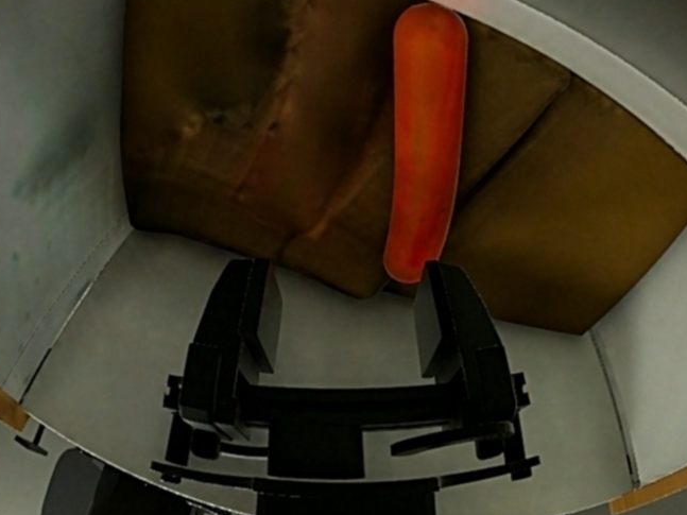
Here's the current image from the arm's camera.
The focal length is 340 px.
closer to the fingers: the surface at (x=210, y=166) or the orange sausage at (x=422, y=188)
The orange sausage at (x=422, y=188)

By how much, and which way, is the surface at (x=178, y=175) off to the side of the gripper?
8 cm to the left

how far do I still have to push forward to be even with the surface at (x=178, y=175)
6 cm

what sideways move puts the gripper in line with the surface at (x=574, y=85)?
9 cm to the right

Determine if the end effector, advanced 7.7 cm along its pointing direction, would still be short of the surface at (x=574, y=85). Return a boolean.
False

